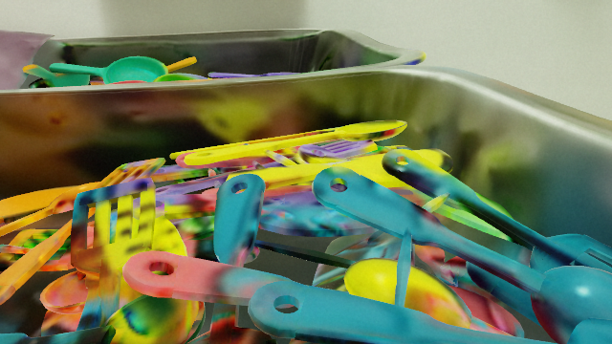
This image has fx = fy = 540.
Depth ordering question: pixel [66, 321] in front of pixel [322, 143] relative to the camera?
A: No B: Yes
B

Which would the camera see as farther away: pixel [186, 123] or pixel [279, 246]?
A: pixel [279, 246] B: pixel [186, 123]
B

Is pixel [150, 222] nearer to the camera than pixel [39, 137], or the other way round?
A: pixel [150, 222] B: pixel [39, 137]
A

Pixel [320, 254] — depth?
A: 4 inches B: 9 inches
A

